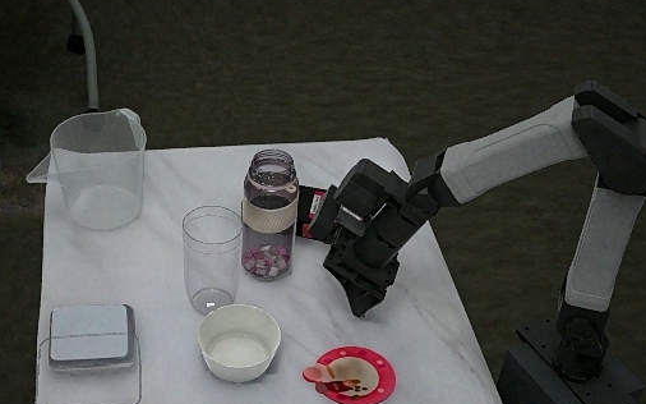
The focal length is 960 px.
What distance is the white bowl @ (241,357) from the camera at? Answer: 1.35 metres.
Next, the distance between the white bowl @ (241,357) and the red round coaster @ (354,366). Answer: 0.16 metres.
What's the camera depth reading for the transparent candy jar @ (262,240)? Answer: 1.42 metres.
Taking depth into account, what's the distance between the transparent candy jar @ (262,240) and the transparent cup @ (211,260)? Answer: 0.12 metres.
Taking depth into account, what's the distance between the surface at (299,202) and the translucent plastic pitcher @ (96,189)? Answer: 0.33 metres.
